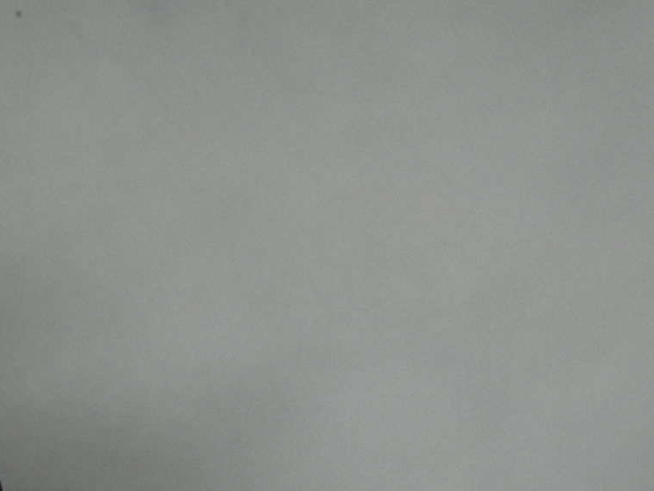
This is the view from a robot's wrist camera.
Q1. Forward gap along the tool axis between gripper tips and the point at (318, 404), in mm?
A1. 156 millimetres.

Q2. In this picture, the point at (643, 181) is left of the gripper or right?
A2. Right.

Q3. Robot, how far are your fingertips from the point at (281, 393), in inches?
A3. Something like 6.8 inches.

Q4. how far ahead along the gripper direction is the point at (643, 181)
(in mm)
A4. Around 208 millimetres forward.

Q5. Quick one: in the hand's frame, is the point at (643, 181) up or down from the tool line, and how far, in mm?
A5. The up/down move of the end effector in its own frame that lines it up with the point at (643, 181) is 32 millimetres down.

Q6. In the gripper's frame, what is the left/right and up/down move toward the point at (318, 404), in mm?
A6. The gripper should go 5 millimetres left and 83 millimetres down.

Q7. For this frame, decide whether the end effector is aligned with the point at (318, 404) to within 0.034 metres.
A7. No

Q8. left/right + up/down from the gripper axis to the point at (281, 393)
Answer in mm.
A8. To line the gripper up with the point at (281, 393) in its own frame, it should move 16 millimetres left and 77 millimetres down.

